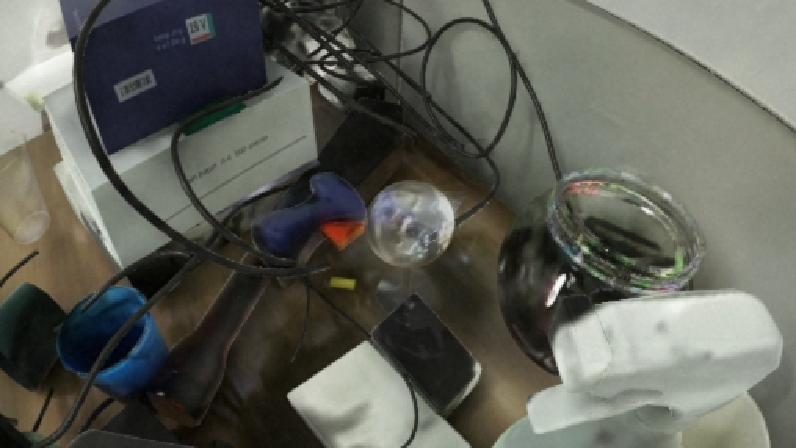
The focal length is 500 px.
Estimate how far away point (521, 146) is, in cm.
54.3
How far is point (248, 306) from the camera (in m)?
0.409
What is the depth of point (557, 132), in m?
0.486
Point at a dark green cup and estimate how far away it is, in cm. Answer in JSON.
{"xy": [16, 339], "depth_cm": 31.9}
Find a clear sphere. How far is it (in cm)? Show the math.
Pixel: (397, 218)
Opposite edges: (374, 250), (452, 237)
Span in the image = sqrt((452 - 374)**2 + (250 - 237)**2) = 79 px
Actual span ~ 5.9 cm
Distance = focal length * actual span / span in the image = 500 * 5.9 / 79 = 37.3 cm
